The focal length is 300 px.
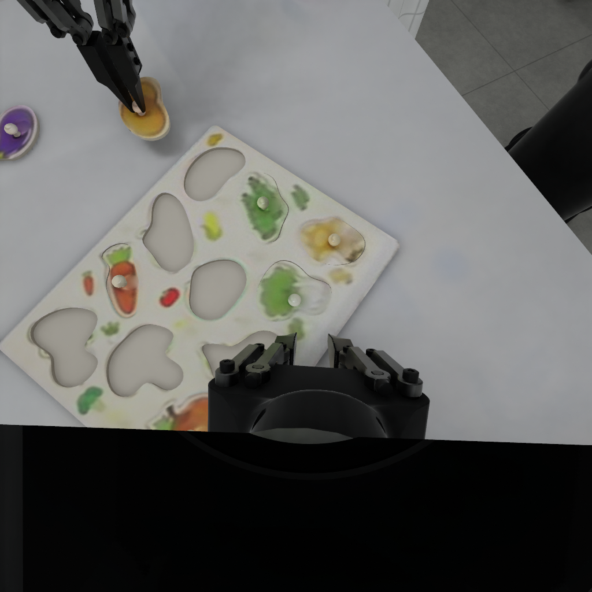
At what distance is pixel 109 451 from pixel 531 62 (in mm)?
1963

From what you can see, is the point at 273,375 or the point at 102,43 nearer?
the point at 273,375

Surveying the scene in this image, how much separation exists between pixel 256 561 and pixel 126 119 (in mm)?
366

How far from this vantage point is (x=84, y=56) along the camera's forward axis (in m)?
0.232

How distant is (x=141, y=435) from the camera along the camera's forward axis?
0.015 meters

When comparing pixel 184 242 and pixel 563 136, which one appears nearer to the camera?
pixel 184 242

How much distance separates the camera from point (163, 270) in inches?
11.05

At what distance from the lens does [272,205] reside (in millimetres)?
298

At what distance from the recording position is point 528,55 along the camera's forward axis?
1321 millimetres

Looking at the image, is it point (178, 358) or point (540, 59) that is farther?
point (540, 59)

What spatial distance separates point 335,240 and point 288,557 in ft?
0.898

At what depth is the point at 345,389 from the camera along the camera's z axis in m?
0.126

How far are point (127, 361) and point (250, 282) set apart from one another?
129 millimetres

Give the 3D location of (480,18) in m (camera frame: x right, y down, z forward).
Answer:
(0.849, -1.280, 1.369)

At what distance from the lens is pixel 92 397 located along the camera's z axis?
25.3 centimetres

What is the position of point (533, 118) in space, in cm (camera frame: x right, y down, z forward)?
(99.1, -74.0, 124.1)

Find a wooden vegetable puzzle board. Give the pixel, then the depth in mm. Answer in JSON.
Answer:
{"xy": [185, 292], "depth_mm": 276}

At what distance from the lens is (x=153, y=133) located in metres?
0.285
